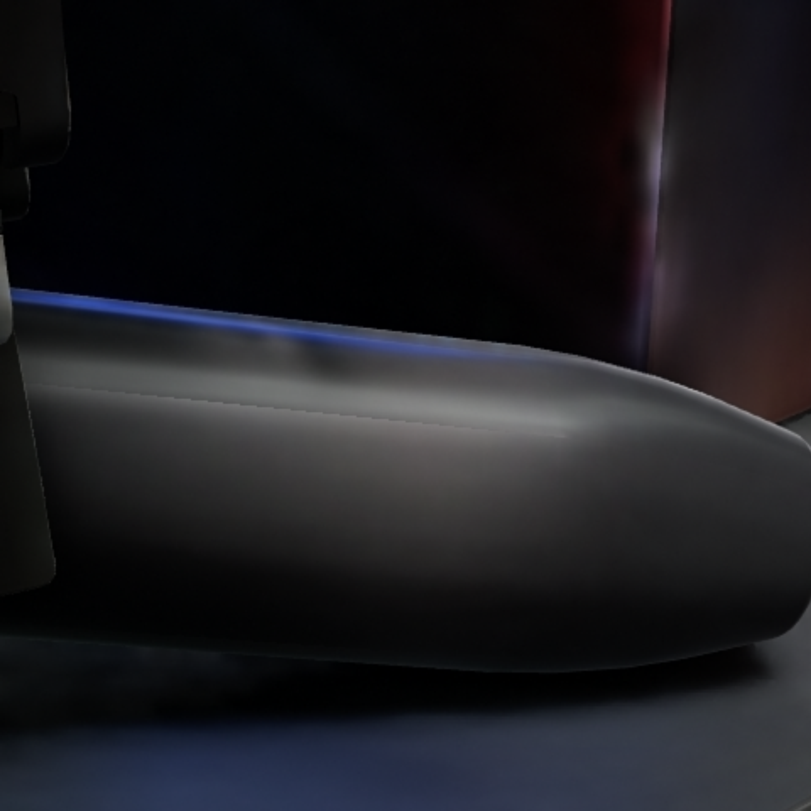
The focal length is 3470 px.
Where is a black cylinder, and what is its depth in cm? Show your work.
Pixel: (181, 475)
Edges: (400, 665), (424, 334)
Span in pixels = √((424 - 400)² + (665 - 334)²) = 332 px
Actual span ≈ 3.8 cm
Distance from the camera = focal length × actual span / span in pixels = 3470 × 3.8 / 332 = 39.7 cm
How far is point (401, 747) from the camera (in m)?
0.393
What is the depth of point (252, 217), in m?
0.513
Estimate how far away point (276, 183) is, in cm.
50.9
